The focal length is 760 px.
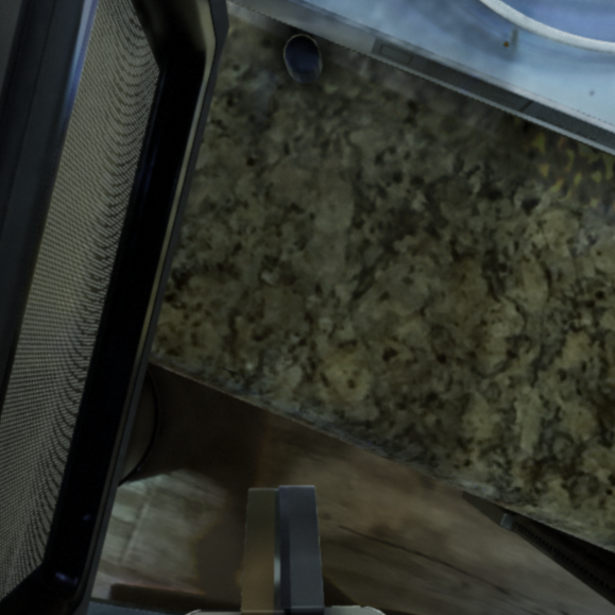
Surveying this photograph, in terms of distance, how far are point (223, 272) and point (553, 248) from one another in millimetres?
202

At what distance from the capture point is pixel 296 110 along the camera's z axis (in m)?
0.47

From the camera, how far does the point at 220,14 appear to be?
409 mm

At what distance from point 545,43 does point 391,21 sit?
0.279 ft

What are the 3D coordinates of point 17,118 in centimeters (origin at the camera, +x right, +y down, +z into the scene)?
(-6.7, -4.3, 18.0)

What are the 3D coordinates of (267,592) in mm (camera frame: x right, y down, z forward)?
(-7, 46, 120)

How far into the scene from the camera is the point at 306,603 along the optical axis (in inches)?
4.62

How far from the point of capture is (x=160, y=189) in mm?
397

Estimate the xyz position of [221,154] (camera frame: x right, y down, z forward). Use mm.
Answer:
(-52, -91, 469)

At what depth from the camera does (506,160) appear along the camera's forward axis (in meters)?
0.48

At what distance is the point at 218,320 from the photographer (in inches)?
18.26

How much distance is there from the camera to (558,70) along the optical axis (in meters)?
0.42

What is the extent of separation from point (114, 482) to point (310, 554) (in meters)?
0.31

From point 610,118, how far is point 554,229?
76mm

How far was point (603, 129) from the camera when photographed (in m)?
0.42

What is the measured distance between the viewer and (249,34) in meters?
0.47

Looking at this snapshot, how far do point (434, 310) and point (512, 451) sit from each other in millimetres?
100

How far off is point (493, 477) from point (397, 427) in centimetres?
6.7
